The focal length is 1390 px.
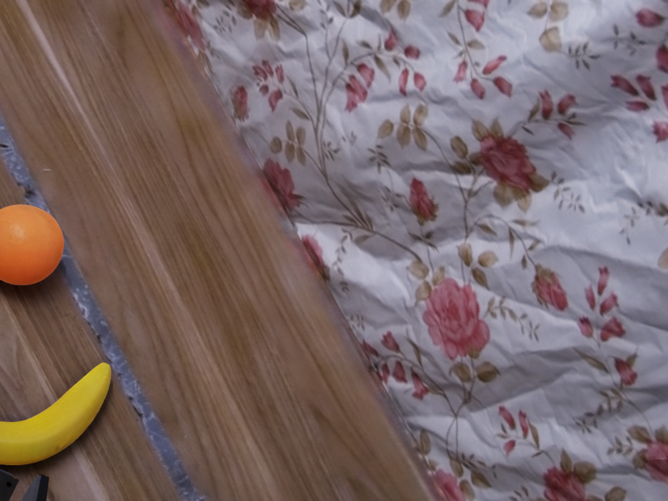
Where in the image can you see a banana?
(50, 424)

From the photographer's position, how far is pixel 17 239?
1.248 m

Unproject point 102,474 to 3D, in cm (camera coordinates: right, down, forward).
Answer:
(-20.7, 20.1, 124.3)

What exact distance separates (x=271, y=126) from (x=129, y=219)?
0.187 metres

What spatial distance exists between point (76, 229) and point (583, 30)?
53.9 centimetres

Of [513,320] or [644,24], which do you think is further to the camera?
[513,320]

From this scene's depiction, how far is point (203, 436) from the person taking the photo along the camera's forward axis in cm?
131.3

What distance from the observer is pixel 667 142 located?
3.690ft

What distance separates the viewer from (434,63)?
127.7 centimetres

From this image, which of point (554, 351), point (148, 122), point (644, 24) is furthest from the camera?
point (148, 122)

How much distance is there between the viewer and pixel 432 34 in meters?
1.276

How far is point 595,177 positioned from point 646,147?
6.0 cm

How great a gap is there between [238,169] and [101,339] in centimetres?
28.6

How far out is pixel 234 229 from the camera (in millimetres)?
1464

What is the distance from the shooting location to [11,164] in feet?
4.505

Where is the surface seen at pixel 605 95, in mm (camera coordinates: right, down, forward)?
(225, -129, 1150)

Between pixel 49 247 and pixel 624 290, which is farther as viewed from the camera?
pixel 49 247

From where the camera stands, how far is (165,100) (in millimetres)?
1514
